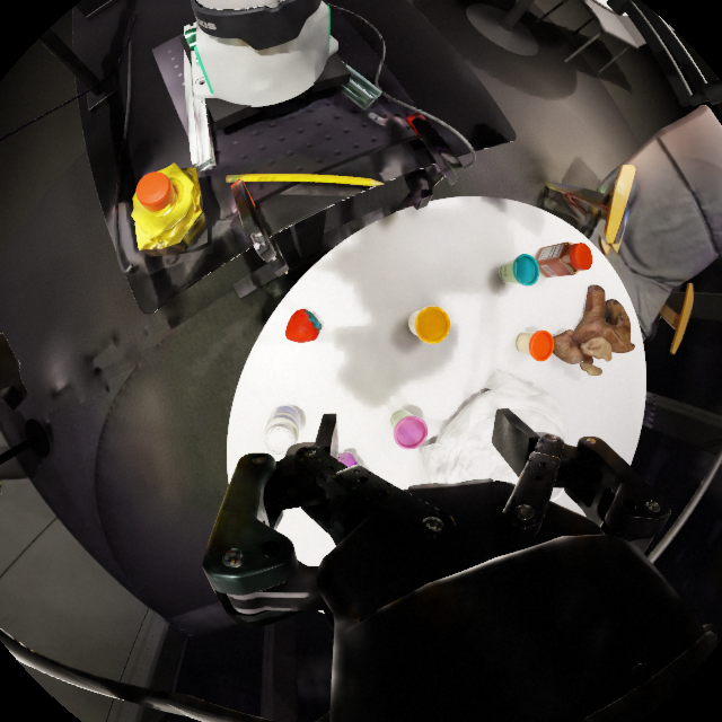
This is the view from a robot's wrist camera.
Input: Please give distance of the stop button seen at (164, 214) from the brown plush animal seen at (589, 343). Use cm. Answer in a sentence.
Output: The real-world distance between the stop button seen at (164, 214) and the brown plush animal seen at (589, 343) is approximately 64.4 cm.
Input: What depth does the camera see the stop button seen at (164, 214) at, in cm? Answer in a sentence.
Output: Measured from the camera, the stop button seen at (164, 214) is 24.3 cm away.
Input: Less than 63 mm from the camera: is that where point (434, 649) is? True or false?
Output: true
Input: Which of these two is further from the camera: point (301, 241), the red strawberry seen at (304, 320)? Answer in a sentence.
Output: When point (301, 241) and the red strawberry seen at (304, 320) are compared by camera distance, the farther is point (301, 241).
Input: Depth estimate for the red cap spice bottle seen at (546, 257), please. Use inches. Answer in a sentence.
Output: Relative to the camera, the red cap spice bottle seen at (546, 257) sits at a depth of 17.4 in.
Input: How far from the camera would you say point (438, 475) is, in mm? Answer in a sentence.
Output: The range from the camera to point (438, 475) is 454 mm.
